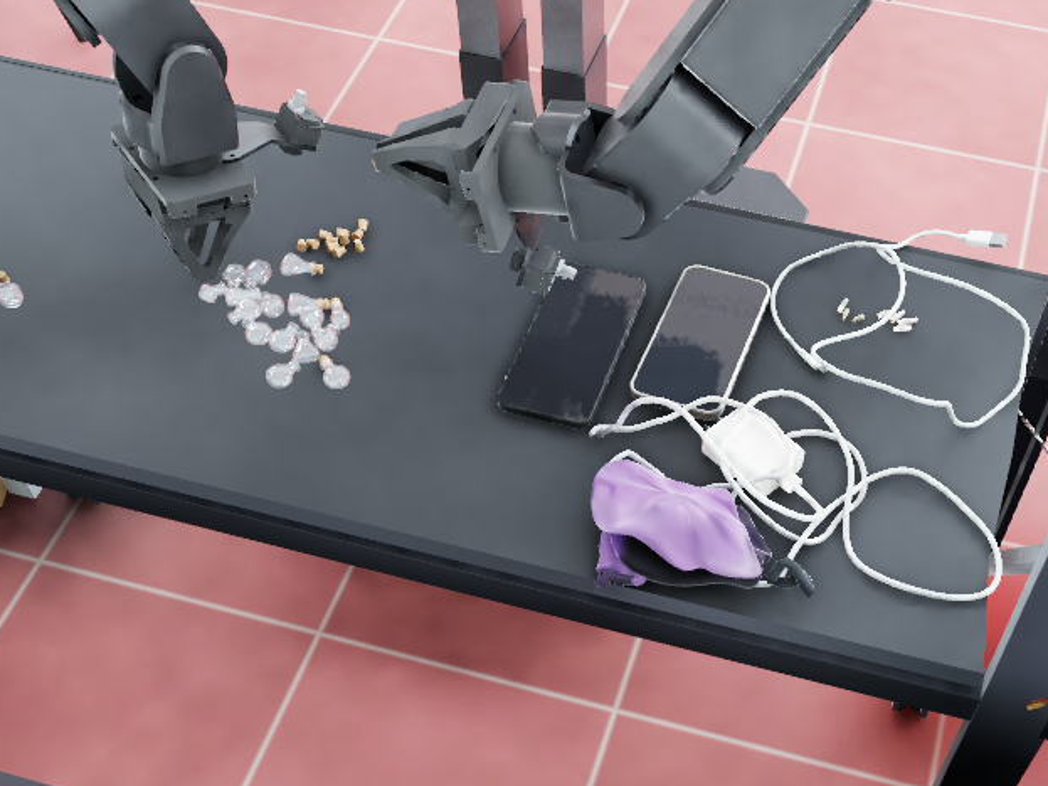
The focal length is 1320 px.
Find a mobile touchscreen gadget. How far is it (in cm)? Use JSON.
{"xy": [720, 327], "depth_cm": 102.9}
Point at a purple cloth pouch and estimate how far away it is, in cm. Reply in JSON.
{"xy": [660, 539], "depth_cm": 88.2}
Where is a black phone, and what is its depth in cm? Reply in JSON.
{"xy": [566, 342], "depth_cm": 102.0}
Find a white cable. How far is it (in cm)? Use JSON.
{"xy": [981, 241], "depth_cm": 108.6}
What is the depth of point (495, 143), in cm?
84.9
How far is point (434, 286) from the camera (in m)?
1.060
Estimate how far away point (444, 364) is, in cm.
101.5
